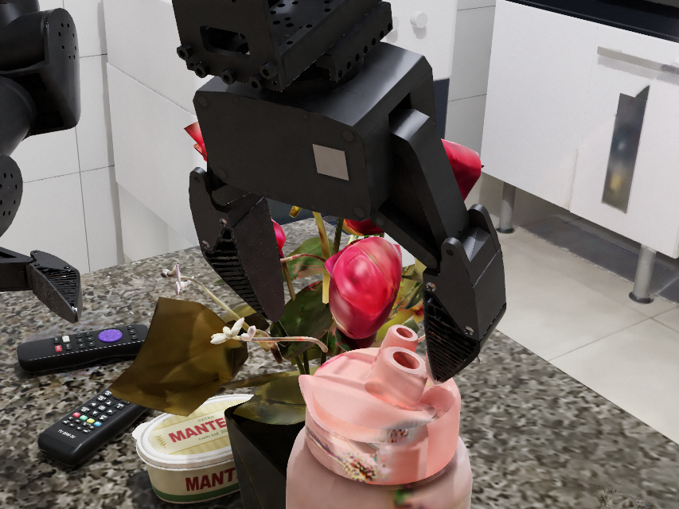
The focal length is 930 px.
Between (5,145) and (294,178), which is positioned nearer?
(294,178)

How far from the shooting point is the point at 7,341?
1.000 meters

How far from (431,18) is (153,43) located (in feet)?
2.205

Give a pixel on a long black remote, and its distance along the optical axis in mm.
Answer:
(109, 415), 850 mm

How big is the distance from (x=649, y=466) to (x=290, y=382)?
362 mm

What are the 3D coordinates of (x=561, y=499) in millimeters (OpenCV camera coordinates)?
(190, 209, 799)

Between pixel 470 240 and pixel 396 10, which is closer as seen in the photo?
pixel 470 240

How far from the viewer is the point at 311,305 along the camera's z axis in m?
0.666

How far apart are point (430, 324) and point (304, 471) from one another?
0.136m

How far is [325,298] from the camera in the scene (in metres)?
0.632

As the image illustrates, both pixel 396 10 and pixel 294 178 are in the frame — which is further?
pixel 396 10

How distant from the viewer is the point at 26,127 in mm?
1032

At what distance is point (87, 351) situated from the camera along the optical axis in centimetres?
95.0

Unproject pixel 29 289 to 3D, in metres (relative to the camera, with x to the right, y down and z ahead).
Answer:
(-0.250, 0.028, 0.752)

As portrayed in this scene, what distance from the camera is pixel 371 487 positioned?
469mm

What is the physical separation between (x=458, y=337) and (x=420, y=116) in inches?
3.84

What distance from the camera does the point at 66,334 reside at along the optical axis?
101.7 cm

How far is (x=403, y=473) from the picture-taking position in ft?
1.525
